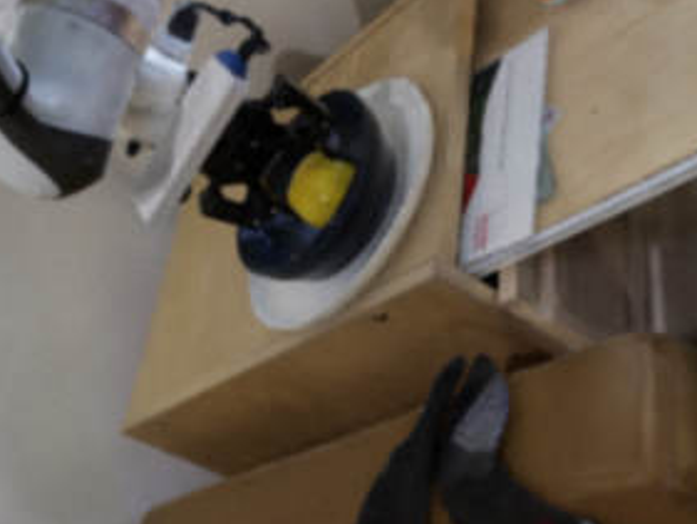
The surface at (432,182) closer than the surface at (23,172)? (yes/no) no
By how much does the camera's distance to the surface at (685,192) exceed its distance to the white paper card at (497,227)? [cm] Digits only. 23.7
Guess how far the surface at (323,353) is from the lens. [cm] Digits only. 90.0
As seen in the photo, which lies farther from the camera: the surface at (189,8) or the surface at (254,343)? surface at (254,343)
